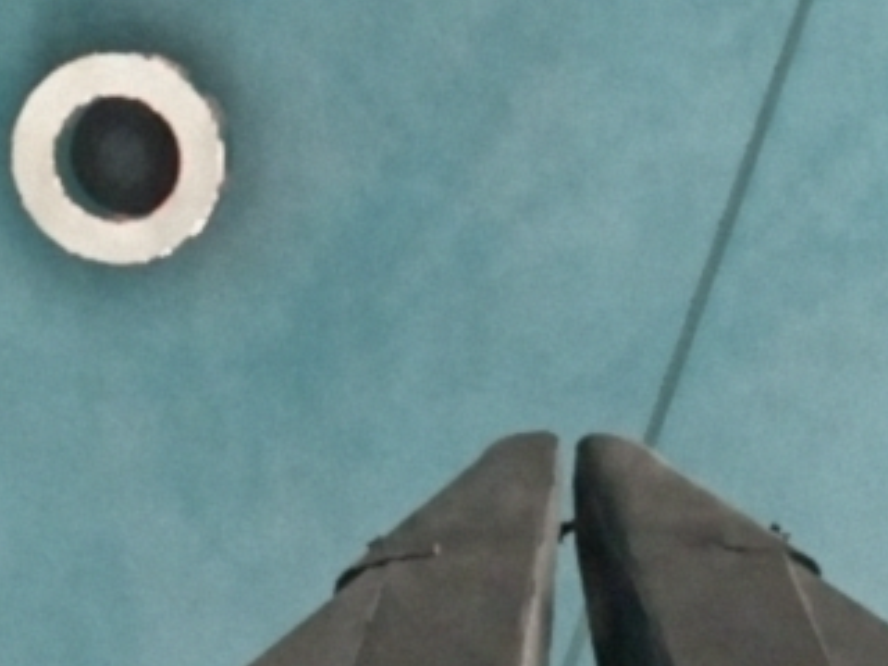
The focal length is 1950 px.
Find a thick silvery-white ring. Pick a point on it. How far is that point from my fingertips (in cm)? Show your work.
Where the fingertips would meet: pixel (570, 488), depth ≈ 14.5 cm
Thick silvery-white ring: pixel (54, 173), depth ≈ 23.2 cm
Forward = object depth - fingertip depth = 23.2 - 14.5 = 8.7 cm
Right of the fingertips ≈ -5.9 cm
Down from the fingertips ≈ -3.2 cm
Straight-line distance = √(forward² + right² + down²) = √(8.7² + (-5.9)² + (-3.2)²) = 11.0 cm
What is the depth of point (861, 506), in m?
0.251
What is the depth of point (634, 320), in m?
0.247
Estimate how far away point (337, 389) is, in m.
0.248
